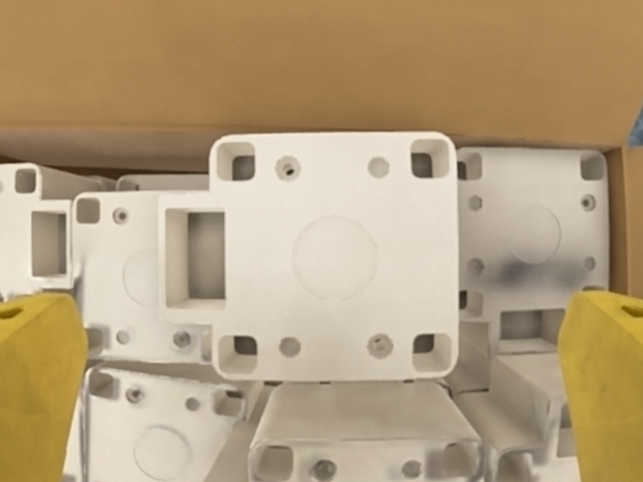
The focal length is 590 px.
Prompt: What's the grasp width for the white plastic socket box at pixel (302,290)? Roughly is fine.
Response: Something like 7 cm.

Prompt: What's the z-distance of the white plastic socket box at pixel (302,290) from the camera? Roughly is fine.
Response: The depth is 14 cm.

